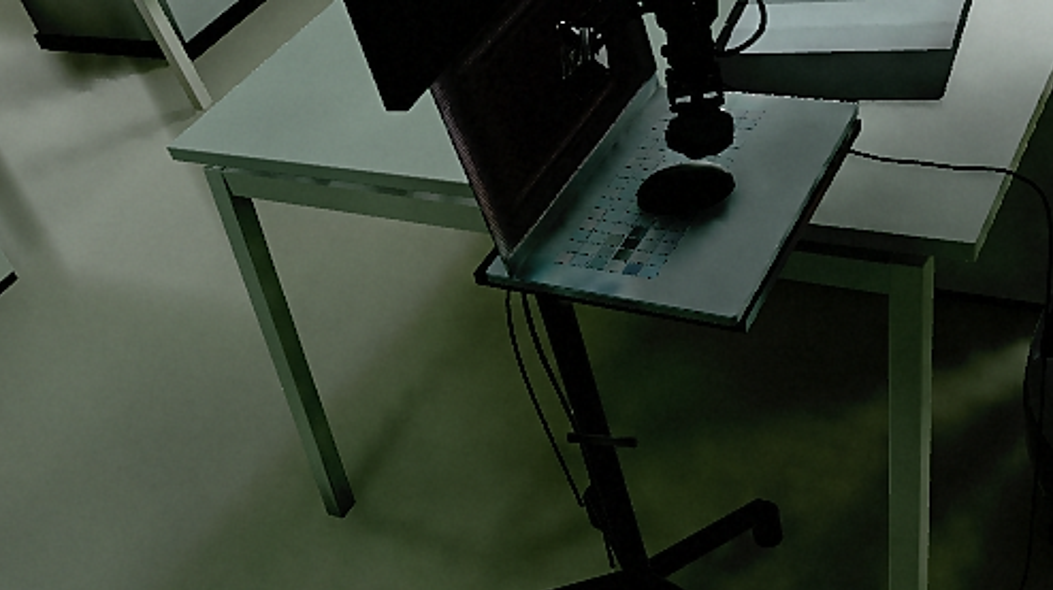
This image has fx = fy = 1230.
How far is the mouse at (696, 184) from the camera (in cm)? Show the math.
Physical size ≈ 9.6 cm
Opposite edges: (637, 199), (733, 176)
Size in pixels = √((733 − 637)² + (199 − 176)²) = 99 px
Depth = focal length × physical size ÷ size in pixels = 1230 × 9.6 ÷ 99 = 119.3 cm
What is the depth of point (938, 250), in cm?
131.3
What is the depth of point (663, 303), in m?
1.125
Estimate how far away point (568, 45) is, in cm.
115.5
